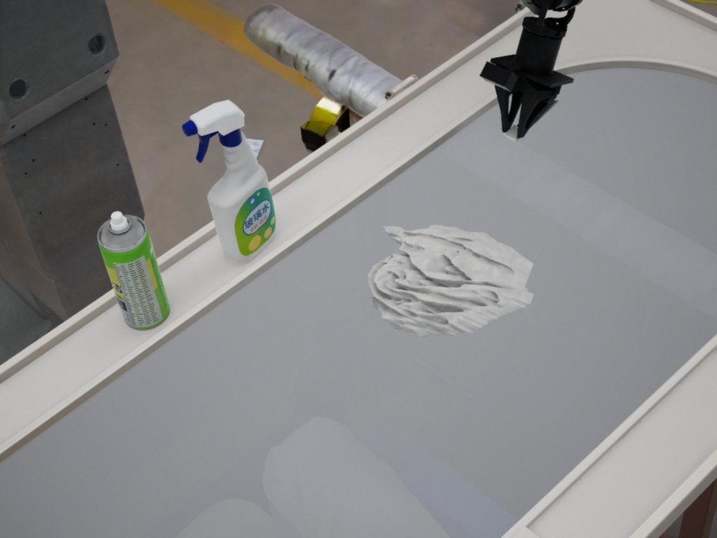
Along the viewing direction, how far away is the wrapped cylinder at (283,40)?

The image puts the wrapped cylinder at (283,40) at a depth of 2.11 m.

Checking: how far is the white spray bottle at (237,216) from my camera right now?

The white spray bottle at (237,216) lies at roughly 1.66 m from the camera.

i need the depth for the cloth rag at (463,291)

The camera sees the cloth rag at (463,291) at a depth of 1.62 m.

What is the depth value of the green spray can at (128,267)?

From the lens, the green spray can at (128,267) is about 1.57 m away.

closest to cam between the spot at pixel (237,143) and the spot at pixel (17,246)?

Weighing the spot at pixel (237,143) against the spot at pixel (17,246) for camera distance, the nearer is the spot at pixel (237,143).

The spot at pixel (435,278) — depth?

The image puts the spot at pixel (435,278) at a depth of 1.63 m.

